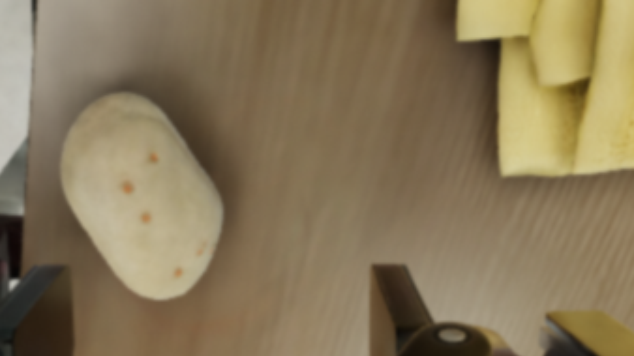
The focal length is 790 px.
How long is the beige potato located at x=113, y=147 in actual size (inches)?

Somewhere around 2 in.

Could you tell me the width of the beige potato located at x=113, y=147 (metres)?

Approximately 0.04 m.

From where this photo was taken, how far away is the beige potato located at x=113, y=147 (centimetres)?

I'd say 21 cm.

